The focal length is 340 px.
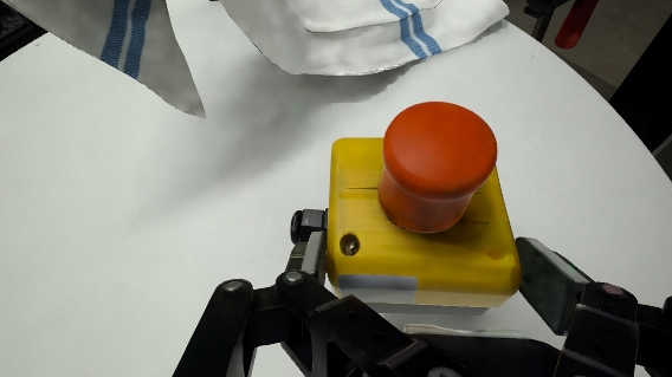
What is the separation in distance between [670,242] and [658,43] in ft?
0.80

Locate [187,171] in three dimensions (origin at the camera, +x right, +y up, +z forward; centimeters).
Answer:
(-14.5, 1.6, 32.5)

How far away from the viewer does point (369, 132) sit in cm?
30.8

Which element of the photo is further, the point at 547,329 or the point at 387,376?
the point at 547,329

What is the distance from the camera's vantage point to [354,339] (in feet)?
0.26

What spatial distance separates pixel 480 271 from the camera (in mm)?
135

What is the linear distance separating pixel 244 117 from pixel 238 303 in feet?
0.91

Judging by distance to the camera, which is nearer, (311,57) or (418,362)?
(418,362)

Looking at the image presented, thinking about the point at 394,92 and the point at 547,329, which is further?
the point at 394,92

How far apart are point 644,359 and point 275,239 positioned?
0.724ft

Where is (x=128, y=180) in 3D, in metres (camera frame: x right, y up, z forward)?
(-0.209, 0.008, 0.334)

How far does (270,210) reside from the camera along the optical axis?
287 mm

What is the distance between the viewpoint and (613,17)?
4.017ft

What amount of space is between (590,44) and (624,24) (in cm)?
13.7

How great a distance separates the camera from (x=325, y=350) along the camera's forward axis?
0.09 m

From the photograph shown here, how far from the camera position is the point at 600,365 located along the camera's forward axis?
0.230 feet

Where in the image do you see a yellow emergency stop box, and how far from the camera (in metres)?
(434,229), 0.132 metres

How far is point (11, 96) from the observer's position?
446 mm
